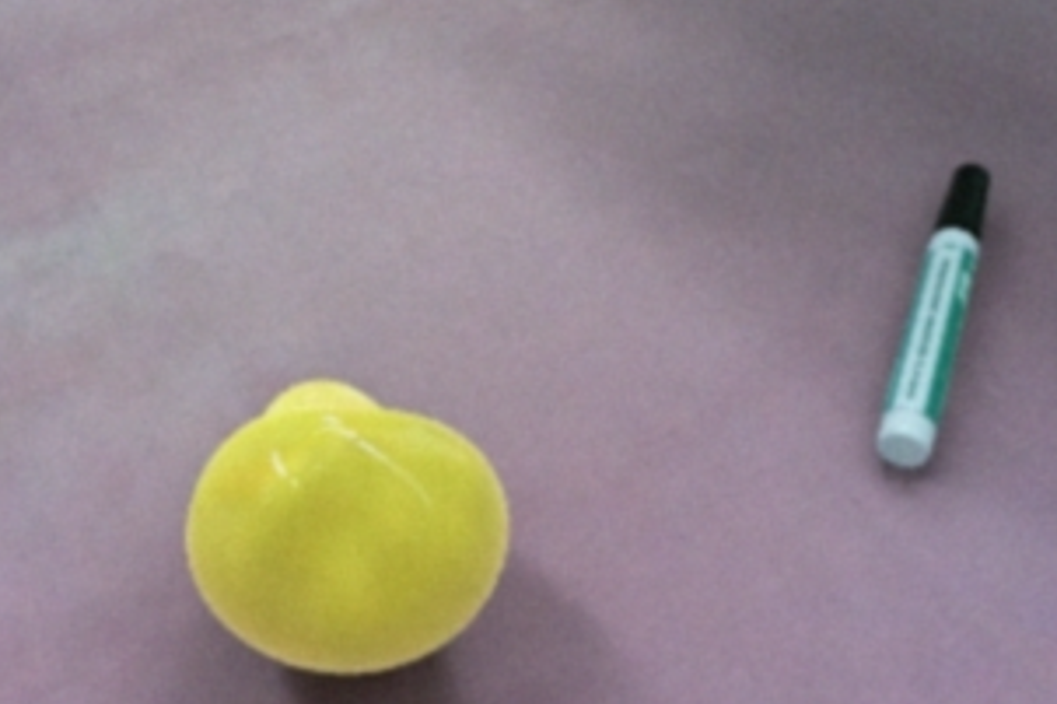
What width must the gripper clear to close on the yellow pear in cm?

It's about 7.1 cm across.

